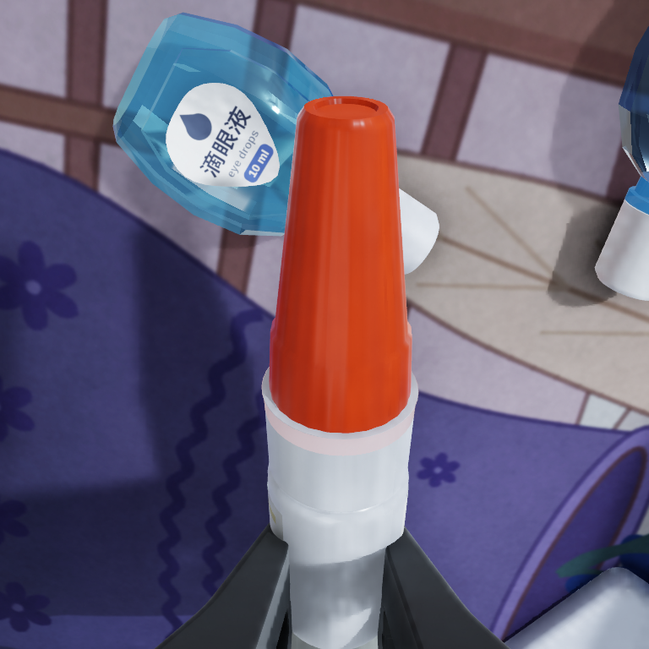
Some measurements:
- How far off is the blue eye drop bottle at (226, 160) from whoever took this picture?
- 97 millimetres
- How much distance separates the camera from the glue bottle at (366, 493)?
- 84 millimetres
- Is it more than 200 millimetres from the camera to the surface at (321, 435)? Write 1 for yes and 0 for no.
- 0
- Quick one: depth of the surface at (621, 469)?
- 144 millimetres
- What's the distance to the surface at (476, 289) from the camera position?
- 126 millimetres
- How much distance separates the camera from the surface at (422, 50)?
- 107 millimetres
- Which is nearer to the camera, would you say: the surface at (608, 610) or the surface at (466, 74)?
- the surface at (466, 74)
